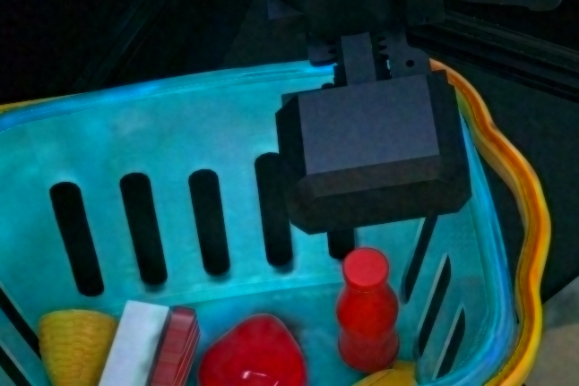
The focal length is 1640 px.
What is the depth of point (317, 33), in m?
0.572
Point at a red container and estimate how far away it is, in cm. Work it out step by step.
Pixel: (367, 305)
Edges: (336, 310), (398, 309)
Apparent span = √((398 − 336)² + (310 − 309)²) = 62 px
True span ≈ 2.9 cm
Distance from the camera = focal length × true span / apparent span = 1640 × 2.9 / 62 = 76.7 cm
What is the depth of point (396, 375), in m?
0.756
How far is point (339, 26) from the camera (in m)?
0.566
